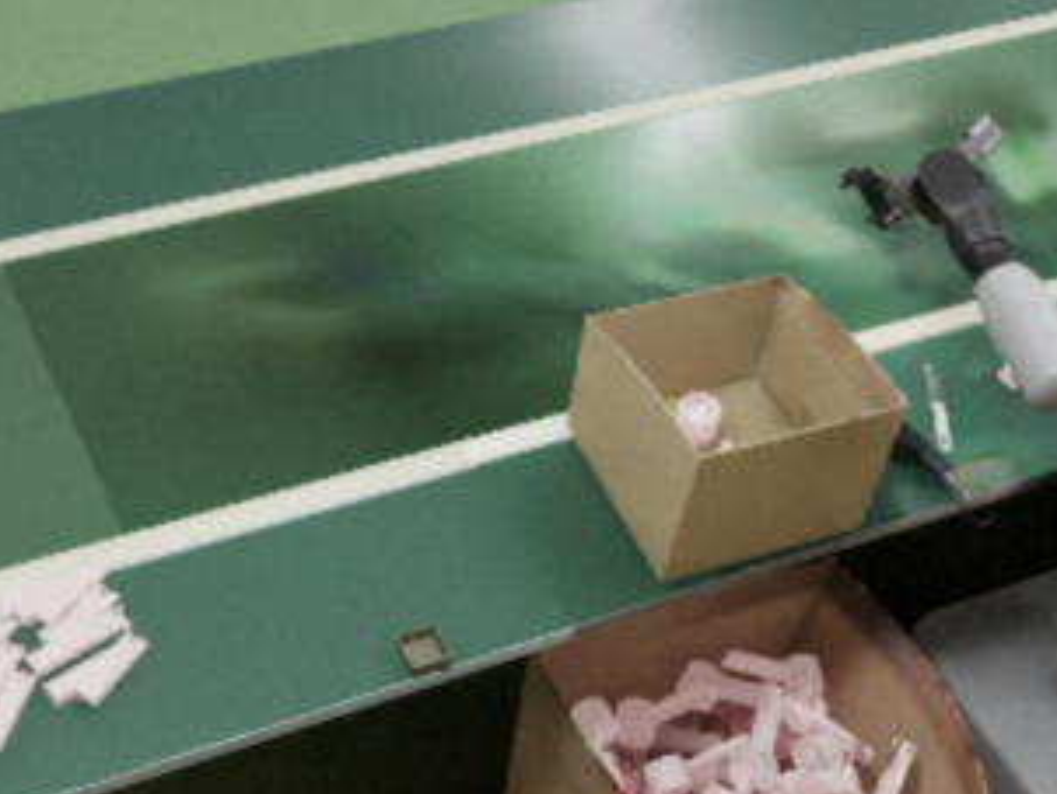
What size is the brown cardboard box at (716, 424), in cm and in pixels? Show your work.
Actual span ≈ 43.6 cm
Edges: (588, 460), (888, 377)
Apparent span = √((888 − 588)² + (460 − 377)²) = 311 px
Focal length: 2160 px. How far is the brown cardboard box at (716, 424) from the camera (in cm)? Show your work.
Distance = focal length × actual span / apparent span = 2160 × 43.6 / 311 = 302.8 cm
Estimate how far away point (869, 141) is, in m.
3.716
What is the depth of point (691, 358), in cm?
314.2
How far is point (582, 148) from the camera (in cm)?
360.5
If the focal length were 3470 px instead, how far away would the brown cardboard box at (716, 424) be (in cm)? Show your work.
Distance = focal length × actual span / apparent span = 3470 × 43.6 / 311 = 486.5 cm
